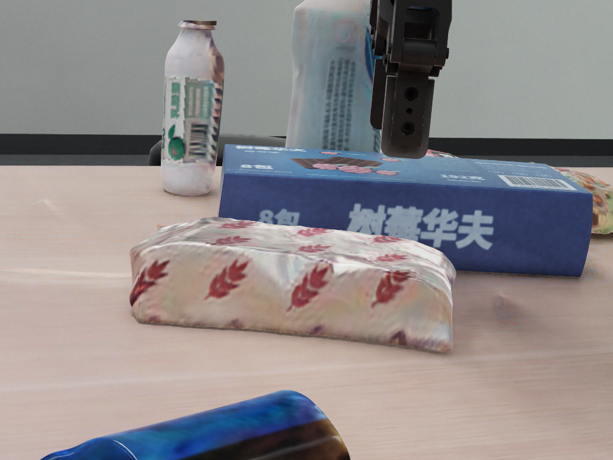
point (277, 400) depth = 0.368 m
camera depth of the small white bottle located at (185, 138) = 0.834 m
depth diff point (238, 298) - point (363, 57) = -0.225 m
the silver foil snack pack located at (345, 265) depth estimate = 0.563 m
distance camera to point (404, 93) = 0.558 m
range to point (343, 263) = 0.565 m
